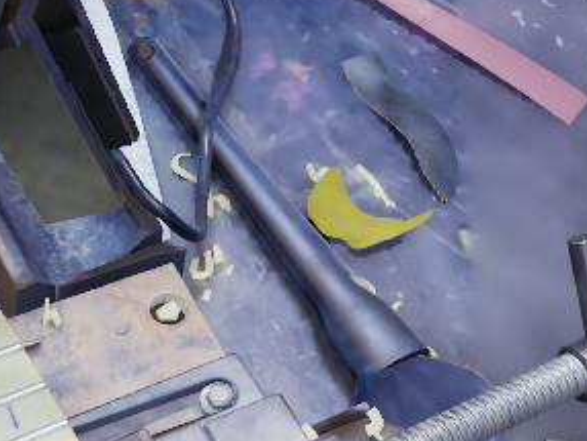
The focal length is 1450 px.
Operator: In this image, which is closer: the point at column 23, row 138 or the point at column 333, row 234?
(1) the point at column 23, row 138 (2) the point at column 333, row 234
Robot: 1
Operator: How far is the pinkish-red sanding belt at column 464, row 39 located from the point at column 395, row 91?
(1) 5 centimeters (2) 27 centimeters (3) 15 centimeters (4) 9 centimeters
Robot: 1
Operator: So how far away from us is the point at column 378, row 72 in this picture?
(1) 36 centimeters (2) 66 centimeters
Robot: 2
